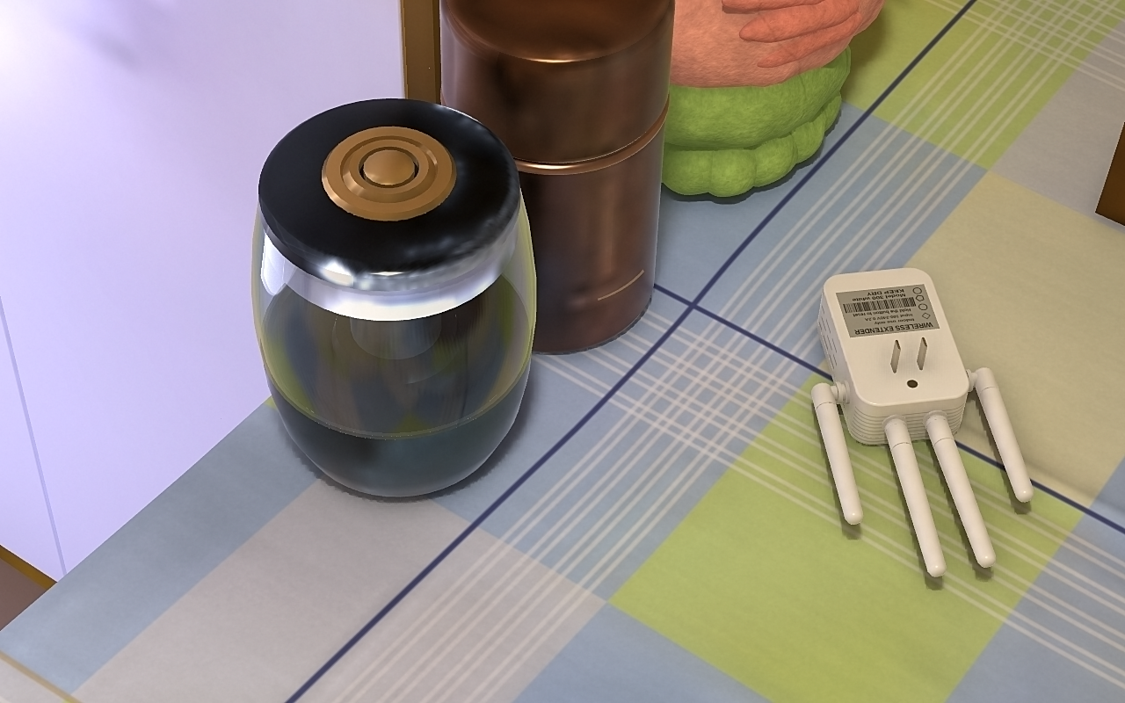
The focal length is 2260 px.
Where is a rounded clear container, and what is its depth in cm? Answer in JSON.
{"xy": [348, 354], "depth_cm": 97.0}
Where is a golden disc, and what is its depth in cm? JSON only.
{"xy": [395, 177], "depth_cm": 96.5}
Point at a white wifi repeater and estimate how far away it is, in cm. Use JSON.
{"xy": [903, 331], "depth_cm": 110.0}
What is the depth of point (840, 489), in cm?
104.4
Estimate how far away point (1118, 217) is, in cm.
119.6
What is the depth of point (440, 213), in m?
0.959
